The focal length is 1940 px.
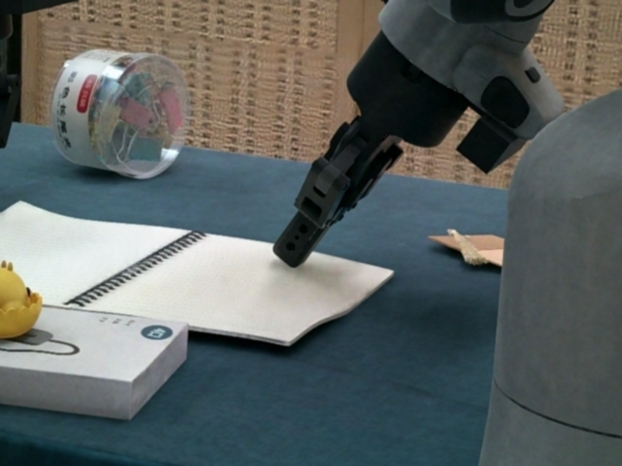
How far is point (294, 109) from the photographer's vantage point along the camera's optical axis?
231.8 cm

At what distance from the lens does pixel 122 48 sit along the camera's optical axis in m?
2.428

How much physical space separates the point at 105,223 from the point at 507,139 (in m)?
0.341

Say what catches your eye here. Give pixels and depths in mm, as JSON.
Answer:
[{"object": "clear plastic jar", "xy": [84, 70], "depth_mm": 1556}, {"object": "white usb hub box", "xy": [134, 349], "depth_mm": 1075}]

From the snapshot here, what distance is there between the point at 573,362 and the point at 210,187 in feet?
3.156

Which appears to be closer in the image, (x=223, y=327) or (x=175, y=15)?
(x=223, y=327)

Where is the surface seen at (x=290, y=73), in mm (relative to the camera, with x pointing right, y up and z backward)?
(-25, 191, -2312)

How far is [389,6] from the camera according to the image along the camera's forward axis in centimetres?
122.3

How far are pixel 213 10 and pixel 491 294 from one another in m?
1.120

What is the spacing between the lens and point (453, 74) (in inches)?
47.19

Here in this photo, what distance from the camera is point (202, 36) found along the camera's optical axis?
2365 millimetres

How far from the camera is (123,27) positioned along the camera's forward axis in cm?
242.1

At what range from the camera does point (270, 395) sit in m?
1.081

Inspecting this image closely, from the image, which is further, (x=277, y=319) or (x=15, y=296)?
(x=277, y=319)

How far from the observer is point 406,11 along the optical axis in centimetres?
120.4

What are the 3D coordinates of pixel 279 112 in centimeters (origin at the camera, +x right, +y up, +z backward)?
(-3.8, 14.5, -233.0)

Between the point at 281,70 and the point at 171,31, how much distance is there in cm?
16.2

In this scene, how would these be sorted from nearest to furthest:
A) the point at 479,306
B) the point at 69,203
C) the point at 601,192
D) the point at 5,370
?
the point at 601,192, the point at 5,370, the point at 479,306, the point at 69,203
